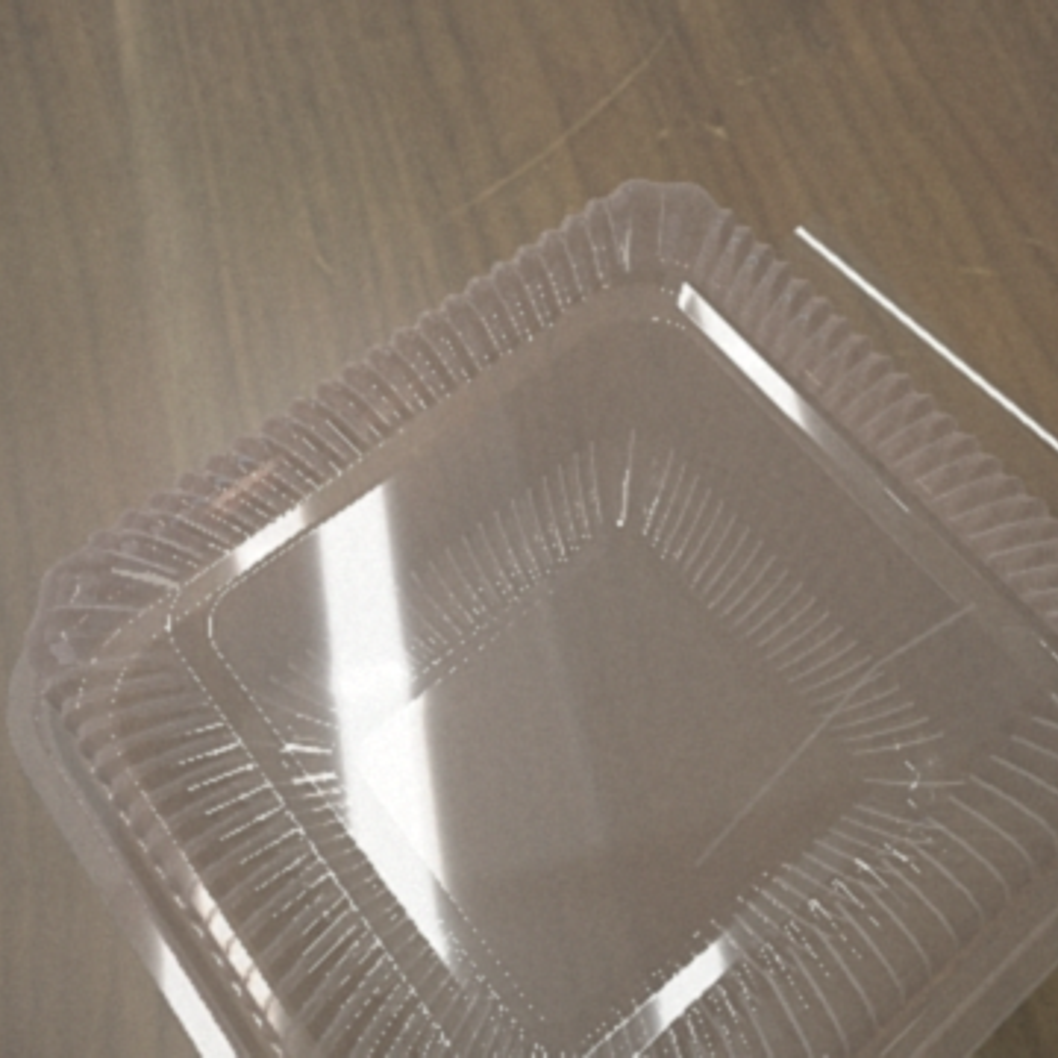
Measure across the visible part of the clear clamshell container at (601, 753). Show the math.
Real size ≈ 15.3 cm
Opposite edges: (185, 1035), (1054, 429)
Apparent size = sqrt((1054 - 185)^2 + (1035 - 429)^2) = 1059 px
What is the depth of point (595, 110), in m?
0.248
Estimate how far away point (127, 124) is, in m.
0.246
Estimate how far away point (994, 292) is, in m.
0.230
